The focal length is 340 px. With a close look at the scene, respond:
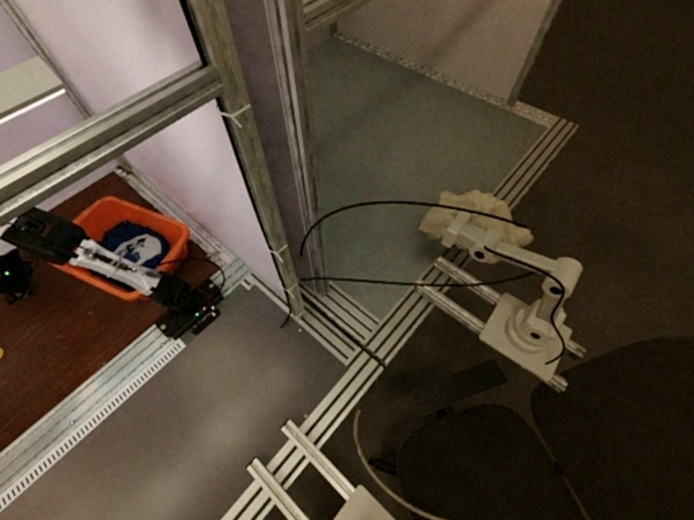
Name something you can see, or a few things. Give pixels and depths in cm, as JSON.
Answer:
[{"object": "orange plastic basin", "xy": [112, 213], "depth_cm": 115.0}]

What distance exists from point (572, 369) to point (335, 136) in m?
1.143

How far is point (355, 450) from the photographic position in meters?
1.505

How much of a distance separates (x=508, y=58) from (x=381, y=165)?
701 millimetres

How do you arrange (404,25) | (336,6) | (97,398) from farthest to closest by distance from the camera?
(404,25), (97,398), (336,6)

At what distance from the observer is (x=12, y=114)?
327 millimetres

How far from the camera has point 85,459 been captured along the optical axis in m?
0.818

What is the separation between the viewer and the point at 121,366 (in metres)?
0.938

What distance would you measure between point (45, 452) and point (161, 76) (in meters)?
0.950

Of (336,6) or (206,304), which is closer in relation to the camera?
(336,6)

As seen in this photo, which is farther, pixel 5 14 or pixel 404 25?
pixel 404 25

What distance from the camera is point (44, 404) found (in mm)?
884

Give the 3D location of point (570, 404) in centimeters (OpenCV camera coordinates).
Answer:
(56.6, 36.8, 90.8)

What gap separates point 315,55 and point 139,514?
1.945 meters

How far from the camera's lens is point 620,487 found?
2.716 ft

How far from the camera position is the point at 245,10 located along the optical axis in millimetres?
421

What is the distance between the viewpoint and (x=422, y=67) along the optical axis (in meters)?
1.694

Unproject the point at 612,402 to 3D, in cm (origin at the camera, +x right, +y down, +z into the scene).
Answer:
(59.0, 31.7, 80.0)
